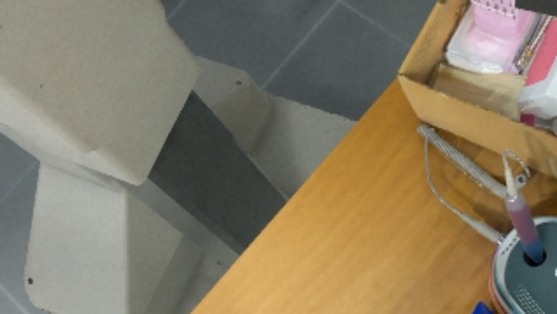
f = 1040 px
(1) What depth would a depth sensor at the camera report for the surface at (144, 157)?
Solution: 47 inches
(2) Distance of the surface at (550, 35) from camera < 30 inches? (Y/N)
Solution: N
(3) Estimate how far from the lens the surface at (141, 281) is.
Solution: 65 inches
(4) Given the surface at (466, 118) and the surface at (98, 183), return the one farther from the camera.
Solution: the surface at (98, 183)
(5) At what distance from the camera does the surface at (141, 123) appear?
Solution: 46 inches
(6) How far back from the lens is the surface at (529, 90)?
Solution: 42 inches
